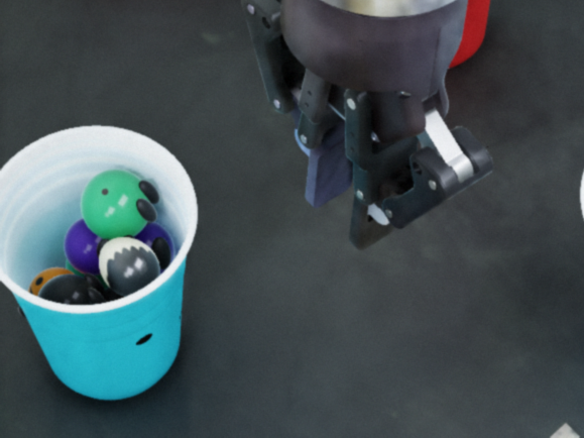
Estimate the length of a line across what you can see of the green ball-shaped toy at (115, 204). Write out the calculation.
Actual size ~ 3.3 cm
Edge pixels: (80, 204), (152, 204)
Size in pixels = 152 - 80 = 72 px
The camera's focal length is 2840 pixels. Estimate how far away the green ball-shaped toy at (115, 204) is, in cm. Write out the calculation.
Distance = focal length * actual size / size in pixels = 2840 * 3.3 / 72 = 130.2 cm
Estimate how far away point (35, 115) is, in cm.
142.6
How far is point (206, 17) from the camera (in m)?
1.458
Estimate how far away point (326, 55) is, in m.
1.123
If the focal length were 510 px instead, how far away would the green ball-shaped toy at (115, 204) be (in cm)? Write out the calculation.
Distance = focal length * actual size / size in pixels = 510 * 3.3 / 72 = 23.4 cm
